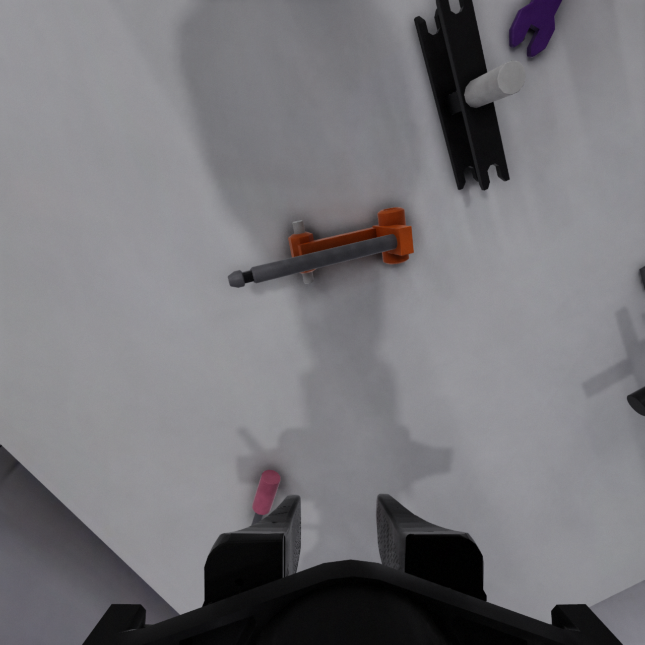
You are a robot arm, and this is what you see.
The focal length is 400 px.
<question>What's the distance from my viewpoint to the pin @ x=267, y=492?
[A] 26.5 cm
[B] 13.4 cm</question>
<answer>A</answer>
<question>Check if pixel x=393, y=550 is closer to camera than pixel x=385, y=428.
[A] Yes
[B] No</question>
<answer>A</answer>
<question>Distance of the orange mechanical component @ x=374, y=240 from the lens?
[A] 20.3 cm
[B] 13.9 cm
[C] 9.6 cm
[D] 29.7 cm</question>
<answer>A</answer>
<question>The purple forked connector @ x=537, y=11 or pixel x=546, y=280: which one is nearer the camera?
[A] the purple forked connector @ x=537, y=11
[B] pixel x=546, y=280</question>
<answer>A</answer>
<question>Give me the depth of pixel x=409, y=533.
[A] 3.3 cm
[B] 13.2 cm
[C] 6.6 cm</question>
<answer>B</answer>
